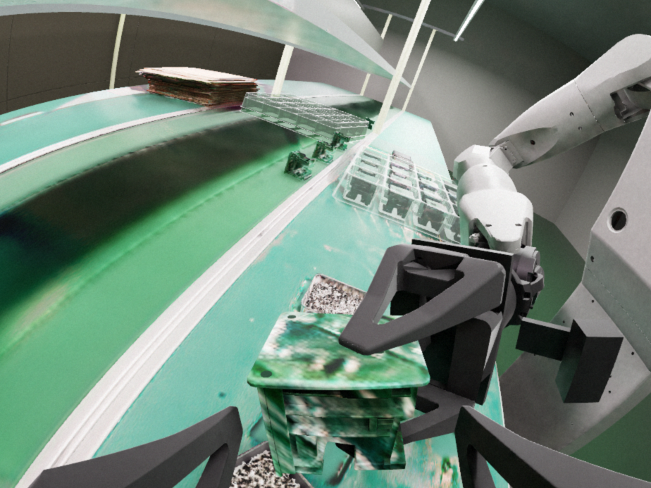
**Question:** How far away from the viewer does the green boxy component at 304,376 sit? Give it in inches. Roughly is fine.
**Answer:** Roughly 4 inches.

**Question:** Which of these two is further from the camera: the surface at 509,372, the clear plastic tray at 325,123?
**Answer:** The clear plastic tray at 325,123.

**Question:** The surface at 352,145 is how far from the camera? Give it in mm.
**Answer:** Roughly 1275 millimeters.

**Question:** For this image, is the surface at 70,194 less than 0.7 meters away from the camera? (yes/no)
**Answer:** Yes.

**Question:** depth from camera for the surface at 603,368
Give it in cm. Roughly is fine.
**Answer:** Roughly 11 centimeters.

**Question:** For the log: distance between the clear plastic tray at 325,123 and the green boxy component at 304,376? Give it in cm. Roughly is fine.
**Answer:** Roughly 114 centimeters.

